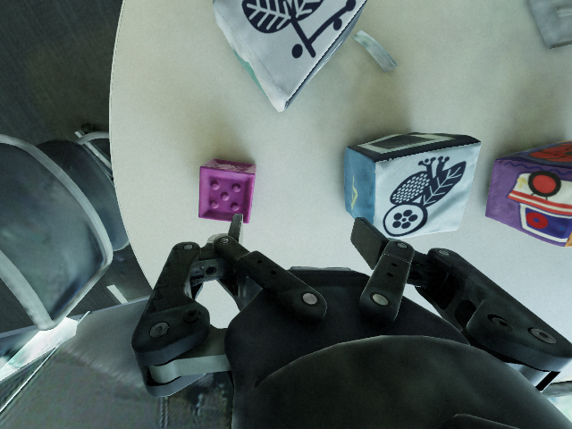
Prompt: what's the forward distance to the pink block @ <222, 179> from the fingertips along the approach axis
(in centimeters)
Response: approximately 4.7 centimeters

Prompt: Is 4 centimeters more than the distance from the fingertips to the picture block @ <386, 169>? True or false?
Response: false

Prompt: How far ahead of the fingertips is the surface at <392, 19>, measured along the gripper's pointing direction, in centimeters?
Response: approximately 9.3 centimeters

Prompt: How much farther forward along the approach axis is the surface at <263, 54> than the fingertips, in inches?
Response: approximately 0.6 inches

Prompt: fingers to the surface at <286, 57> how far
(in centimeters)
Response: approximately 11.4 centimeters

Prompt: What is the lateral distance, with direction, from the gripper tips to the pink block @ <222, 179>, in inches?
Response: 2.6 inches left

